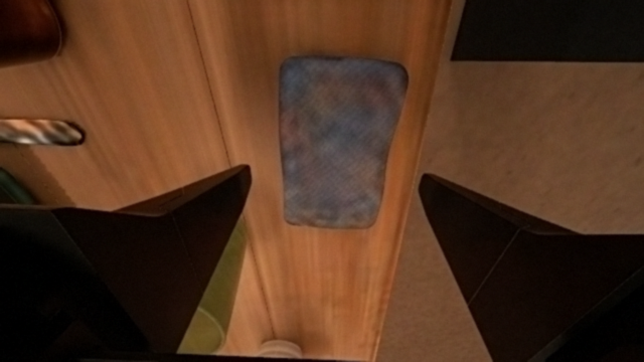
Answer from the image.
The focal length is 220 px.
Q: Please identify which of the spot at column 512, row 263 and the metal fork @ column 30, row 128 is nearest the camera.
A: The spot at column 512, row 263
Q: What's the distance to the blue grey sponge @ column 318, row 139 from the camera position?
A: Around 12.3 centimeters
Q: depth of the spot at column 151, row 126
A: Around 14.9 centimeters
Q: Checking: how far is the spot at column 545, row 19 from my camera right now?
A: Around 28.9 centimeters
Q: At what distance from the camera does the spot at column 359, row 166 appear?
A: Around 13.1 centimeters
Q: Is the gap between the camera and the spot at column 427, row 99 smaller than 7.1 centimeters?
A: Nope
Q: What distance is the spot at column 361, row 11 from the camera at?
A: Around 11.6 centimeters
